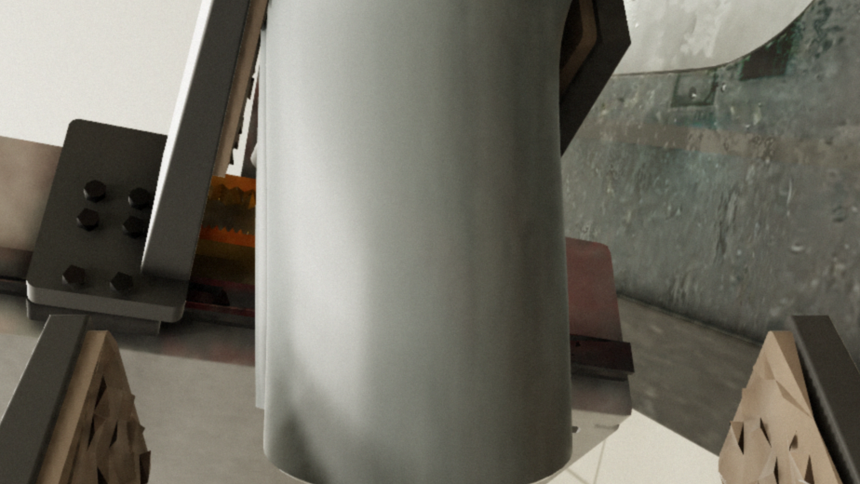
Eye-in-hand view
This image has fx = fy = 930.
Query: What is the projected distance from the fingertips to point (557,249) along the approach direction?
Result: 1.3 cm
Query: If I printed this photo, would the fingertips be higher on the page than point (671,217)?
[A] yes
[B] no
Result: [B] no
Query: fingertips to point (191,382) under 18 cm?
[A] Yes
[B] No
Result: [A] Yes
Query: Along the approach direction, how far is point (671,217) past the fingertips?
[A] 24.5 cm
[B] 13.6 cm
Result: [A] 24.5 cm
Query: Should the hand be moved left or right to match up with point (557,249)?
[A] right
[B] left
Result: [A] right
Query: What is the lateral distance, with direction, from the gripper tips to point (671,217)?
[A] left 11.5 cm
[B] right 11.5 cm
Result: [B] right 11.5 cm
